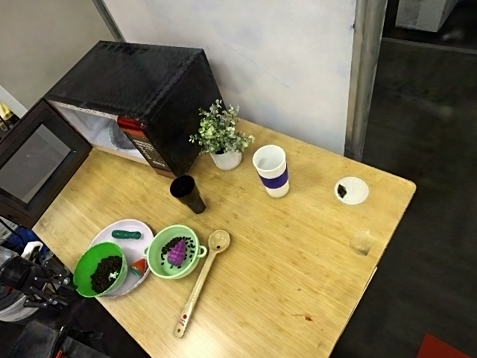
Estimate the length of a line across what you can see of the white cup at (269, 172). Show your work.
True size ≈ 8.3 cm
Edge pixels: (259, 177), (286, 165)
Apparent size = √((286 - 259)² + (177 - 165)²) = 30 px
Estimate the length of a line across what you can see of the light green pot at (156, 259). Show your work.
True size ≈ 15.4 cm
Edge pixels: (153, 273), (194, 232)
Apparent size = √((194 - 153)² + (273 - 232)²) = 58 px
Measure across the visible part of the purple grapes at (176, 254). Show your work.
True size ≈ 8.8 cm
Edge pixels: (171, 268), (183, 239)
Apparent size = √((183 - 171)² + (268 - 239)²) = 31 px
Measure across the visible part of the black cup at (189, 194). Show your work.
True size ≈ 7.0 cm
Edge pixels: (181, 203), (198, 186)
Apparent size = √((198 - 181)² + (203 - 186)²) = 24 px
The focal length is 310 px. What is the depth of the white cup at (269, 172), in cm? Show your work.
Distance from the camera = focal length · true size / apparent size = 310 · 8.3 / 30 = 85.8 cm
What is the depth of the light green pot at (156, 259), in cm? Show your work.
Distance from the camera = focal length · true size / apparent size = 310 · 15.4 / 58 = 82.3 cm
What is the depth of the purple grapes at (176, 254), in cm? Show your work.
Distance from the camera = focal length · true size / apparent size = 310 · 8.8 / 31 = 88.0 cm
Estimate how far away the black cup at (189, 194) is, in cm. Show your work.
Distance from the camera = focal length · true size / apparent size = 310 · 7.0 / 24 = 90.4 cm
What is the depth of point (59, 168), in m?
1.142
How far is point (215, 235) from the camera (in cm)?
90.8
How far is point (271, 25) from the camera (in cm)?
81.1
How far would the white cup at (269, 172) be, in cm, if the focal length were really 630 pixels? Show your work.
Distance from the camera = focal length · true size / apparent size = 630 · 8.3 / 30 = 174.3 cm
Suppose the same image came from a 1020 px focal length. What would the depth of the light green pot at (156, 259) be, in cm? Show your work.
Distance from the camera = focal length · true size / apparent size = 1020 · 15.4 / 58 = 270.8 cm
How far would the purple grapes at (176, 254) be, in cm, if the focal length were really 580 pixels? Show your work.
Distance from the camera = focal length · true size / apparent size = 580 · 8.8 / 31 = 164.6 cm
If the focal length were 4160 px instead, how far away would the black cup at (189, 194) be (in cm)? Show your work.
Distance from the camera = focal length · true size / apparent size = 4160 · 7.0 / 24 = 1213.3 cm
